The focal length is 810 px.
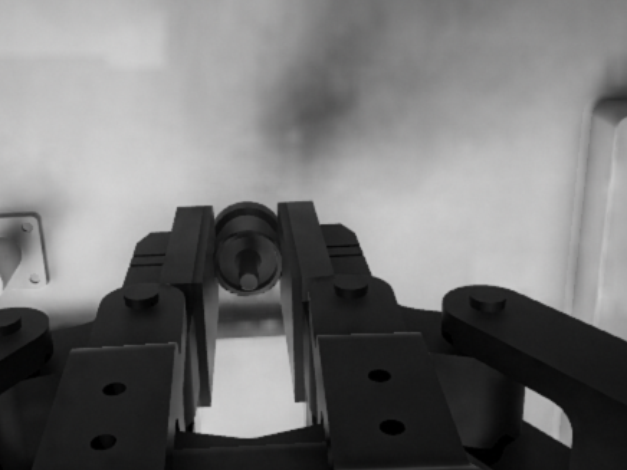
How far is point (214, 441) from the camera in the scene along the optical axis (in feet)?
0.289

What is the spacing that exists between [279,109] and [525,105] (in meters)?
0.053

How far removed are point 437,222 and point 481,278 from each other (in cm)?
1.8

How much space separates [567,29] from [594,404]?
0.332 ft

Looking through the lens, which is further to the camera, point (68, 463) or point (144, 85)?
point (144, 85)

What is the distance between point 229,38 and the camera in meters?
0.165

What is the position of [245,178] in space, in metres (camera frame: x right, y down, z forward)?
(-0.015, -0.012, 0.177)

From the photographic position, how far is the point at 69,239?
17.9cm

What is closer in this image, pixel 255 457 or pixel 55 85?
pixel 255 457

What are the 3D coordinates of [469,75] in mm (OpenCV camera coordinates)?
(33, -34, 173)

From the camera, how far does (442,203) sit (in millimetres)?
184

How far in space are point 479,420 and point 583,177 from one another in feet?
0.291

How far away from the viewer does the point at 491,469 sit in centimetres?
11.1

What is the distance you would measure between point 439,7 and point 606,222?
0.057m

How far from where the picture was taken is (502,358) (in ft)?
0.341

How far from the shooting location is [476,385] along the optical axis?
11.1 cm

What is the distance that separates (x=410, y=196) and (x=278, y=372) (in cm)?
5.0

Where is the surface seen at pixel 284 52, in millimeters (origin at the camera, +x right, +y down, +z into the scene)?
(-6, -38, 168)

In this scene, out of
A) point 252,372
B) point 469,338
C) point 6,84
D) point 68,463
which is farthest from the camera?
point 252,372

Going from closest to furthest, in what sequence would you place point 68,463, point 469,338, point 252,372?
1. point 68,463
2. point 469,338
3. point 252,372

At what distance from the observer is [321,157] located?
0.177 meters

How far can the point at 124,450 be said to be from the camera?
2.97 inches

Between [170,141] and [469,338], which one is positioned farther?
[170,141]
